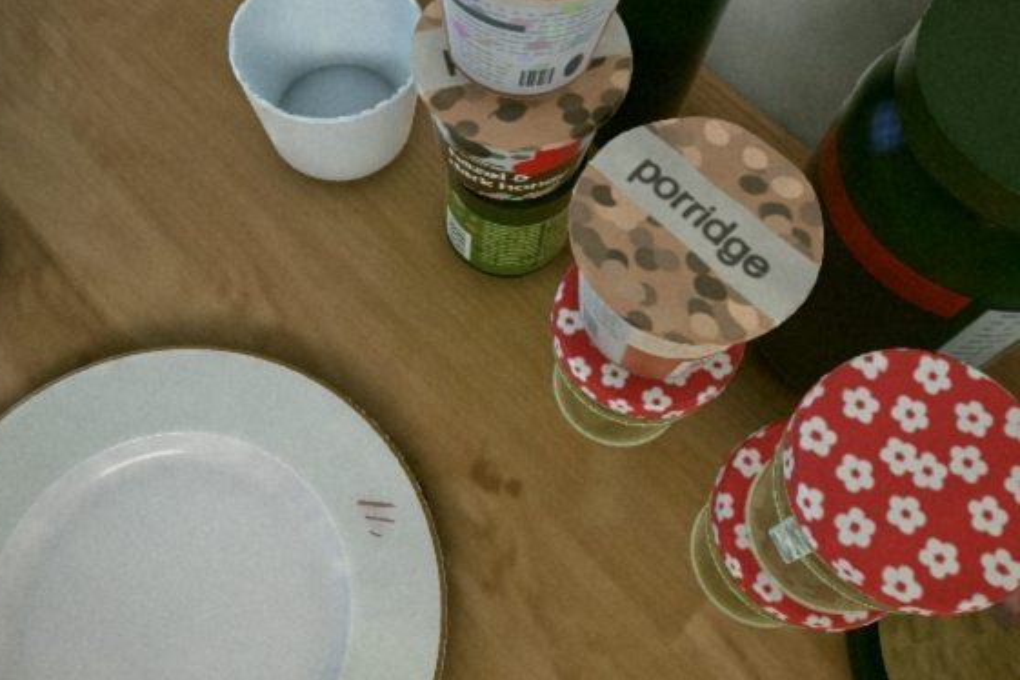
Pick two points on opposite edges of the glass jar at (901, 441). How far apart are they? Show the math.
Actual span ≈ 8.0 cm
Endpoints: (901, 349), (901, 610)
Apparent span = 610 - 349 = 261 px
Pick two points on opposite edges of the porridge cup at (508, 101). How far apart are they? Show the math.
Actual span ≈ 8.0 cm
Endpoints: (418, 94), (616, 110)
Apparent span = √((616 - 418)² + (110 - 94)²) = 199 px
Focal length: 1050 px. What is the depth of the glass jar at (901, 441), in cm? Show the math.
Distance = focal length × actual span / apparent span = 1050 × 8.0 / 261 = 32.2 cm
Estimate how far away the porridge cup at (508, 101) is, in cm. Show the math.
Distance = focal length × actual span / apparent span = 1050 × 8.0 / 199 = 42.2 cm
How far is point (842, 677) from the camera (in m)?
0.470
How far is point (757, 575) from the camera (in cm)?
39.8
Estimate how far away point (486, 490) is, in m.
0.505
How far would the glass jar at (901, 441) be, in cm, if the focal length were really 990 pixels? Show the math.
Distance = focal length × actual span / apparent span = 990 × 8.0 / 261 = 30.3 cm
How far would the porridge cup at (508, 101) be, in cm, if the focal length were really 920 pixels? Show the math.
Distance = focal length × actual span / apparent span = 920 × 8.0 / 199 = 37.0 cm
